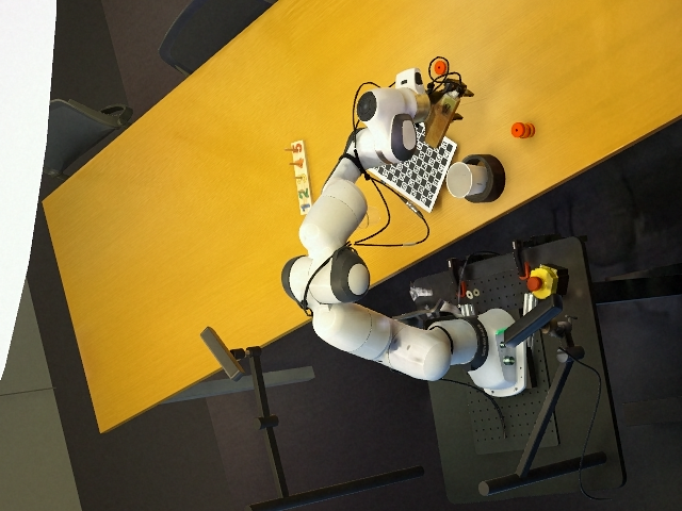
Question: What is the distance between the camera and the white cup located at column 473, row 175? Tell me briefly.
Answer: Roughly 11.1 feet from the viewpoint.

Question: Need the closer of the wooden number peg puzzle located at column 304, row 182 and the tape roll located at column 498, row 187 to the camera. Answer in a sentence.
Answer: That's the tape roll.

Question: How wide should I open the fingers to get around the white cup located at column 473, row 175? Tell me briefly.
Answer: About 0.3 feet across.

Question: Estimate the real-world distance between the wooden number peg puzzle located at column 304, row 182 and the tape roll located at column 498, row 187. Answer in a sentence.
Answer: I'd say 2.5 feet.

